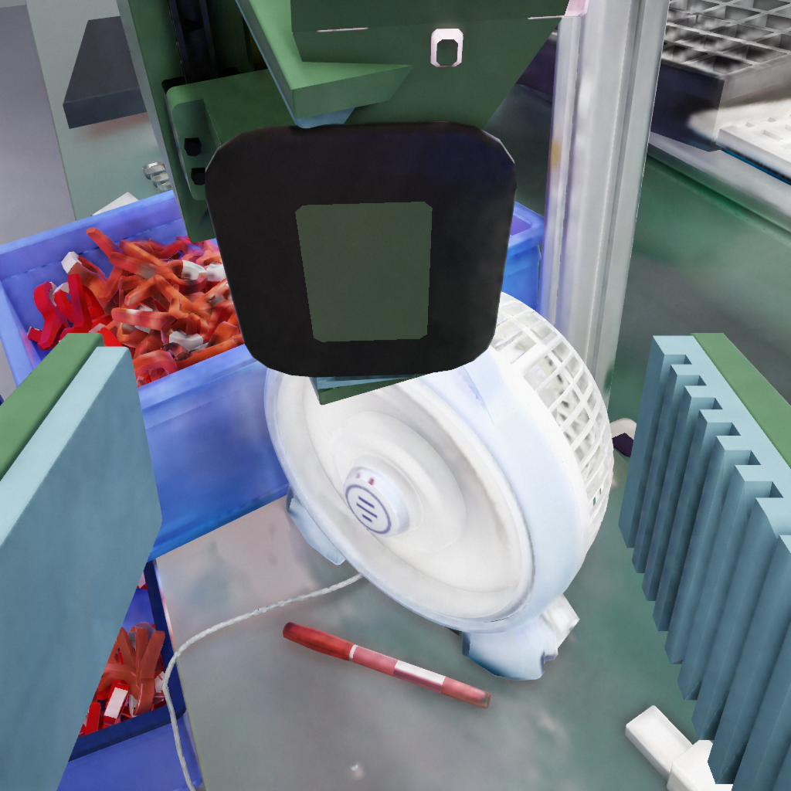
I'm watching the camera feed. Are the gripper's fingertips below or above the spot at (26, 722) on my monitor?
above
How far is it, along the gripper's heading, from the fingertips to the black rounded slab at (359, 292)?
approximately 2.7 cm
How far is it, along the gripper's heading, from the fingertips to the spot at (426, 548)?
approximately 29.1 cm
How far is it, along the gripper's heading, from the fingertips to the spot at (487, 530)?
approximately 27.7 cm
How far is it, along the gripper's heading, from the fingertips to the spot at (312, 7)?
approximately 1.6 cm
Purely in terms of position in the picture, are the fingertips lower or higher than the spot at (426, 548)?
higher
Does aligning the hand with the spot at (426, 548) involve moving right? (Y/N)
Y
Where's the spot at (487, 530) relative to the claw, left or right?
right
